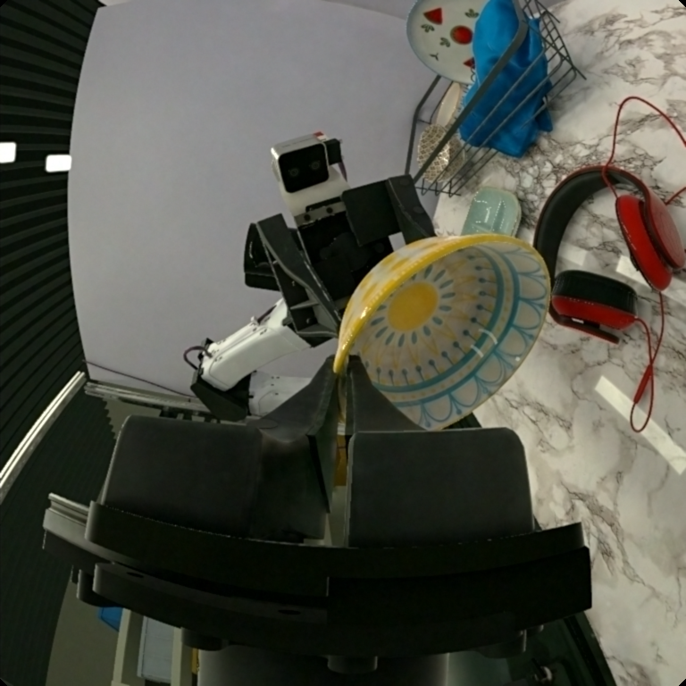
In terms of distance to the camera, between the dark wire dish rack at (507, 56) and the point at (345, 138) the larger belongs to the point at (345, 138).
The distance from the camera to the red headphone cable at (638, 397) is 212 mm.
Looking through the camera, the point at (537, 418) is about 355 mm away.
